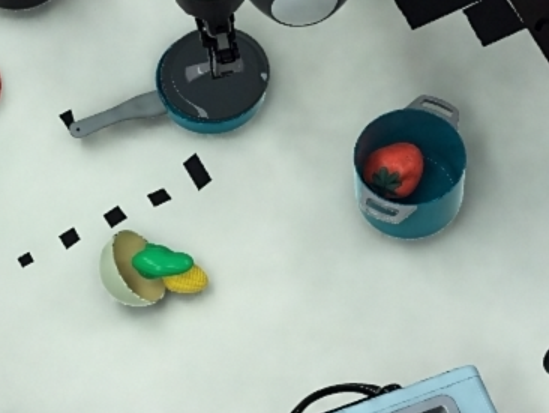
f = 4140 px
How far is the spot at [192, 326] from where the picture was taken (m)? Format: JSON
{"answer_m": 4.15}
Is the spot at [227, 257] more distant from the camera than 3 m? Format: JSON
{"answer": true}
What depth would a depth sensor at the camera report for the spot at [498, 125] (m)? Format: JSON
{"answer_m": 4.26}
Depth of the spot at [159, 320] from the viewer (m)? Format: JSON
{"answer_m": 4.16}
